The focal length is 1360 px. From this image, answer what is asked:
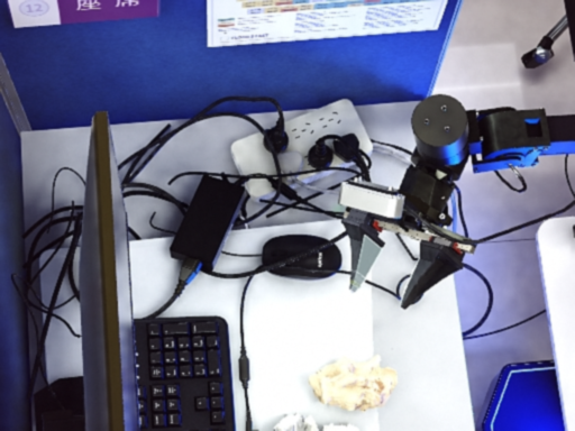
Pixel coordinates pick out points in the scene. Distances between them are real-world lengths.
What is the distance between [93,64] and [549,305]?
716mm

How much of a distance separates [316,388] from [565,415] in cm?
36.5

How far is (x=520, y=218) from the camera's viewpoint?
2.730 metres

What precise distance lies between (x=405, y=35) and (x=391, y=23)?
0.056m

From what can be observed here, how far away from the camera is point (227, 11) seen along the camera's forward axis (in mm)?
1664

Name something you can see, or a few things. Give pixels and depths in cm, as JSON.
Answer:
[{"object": "black plug", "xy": [316, 157], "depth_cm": 192.4}, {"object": "charger", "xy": [191, 237], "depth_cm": 184.7}, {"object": "light brown paper ball", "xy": [346, 392], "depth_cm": 176.6}, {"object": "black computer mouse", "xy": [283, 251], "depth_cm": 183.8}, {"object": "black monitor", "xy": [111, 337], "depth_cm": 132.7}]

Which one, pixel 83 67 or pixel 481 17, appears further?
pixel 481 17

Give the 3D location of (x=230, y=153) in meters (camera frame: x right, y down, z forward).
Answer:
(-0.082, -0.090, 1.976)

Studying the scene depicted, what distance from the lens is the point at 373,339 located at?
189.8 cm

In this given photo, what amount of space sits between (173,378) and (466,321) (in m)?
1.006

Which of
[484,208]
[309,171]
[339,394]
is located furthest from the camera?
[484,208]

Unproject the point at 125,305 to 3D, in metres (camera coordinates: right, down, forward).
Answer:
(-0.181, 0.101, 1.521)

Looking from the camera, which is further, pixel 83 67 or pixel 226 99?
pixel 226 99

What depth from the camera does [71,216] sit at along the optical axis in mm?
1879

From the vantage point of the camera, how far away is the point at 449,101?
1443mm

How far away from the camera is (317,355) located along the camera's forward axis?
183.1 cm

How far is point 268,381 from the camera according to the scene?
1819 mm

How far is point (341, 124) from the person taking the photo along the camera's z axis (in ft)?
6.437
